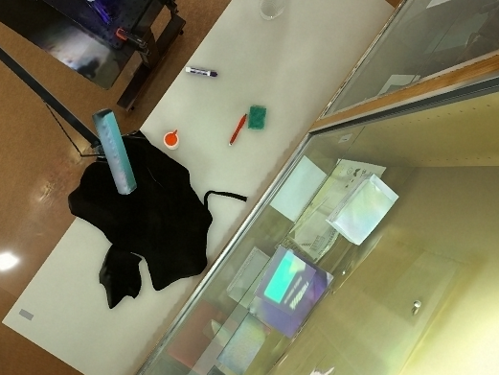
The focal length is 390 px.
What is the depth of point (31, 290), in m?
1.45
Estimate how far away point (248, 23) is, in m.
1.46
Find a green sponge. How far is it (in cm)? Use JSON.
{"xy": [255, 118], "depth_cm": 146.3}
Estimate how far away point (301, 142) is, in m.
1.39
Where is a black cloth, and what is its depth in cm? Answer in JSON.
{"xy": [147, 212], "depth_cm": 140.9}
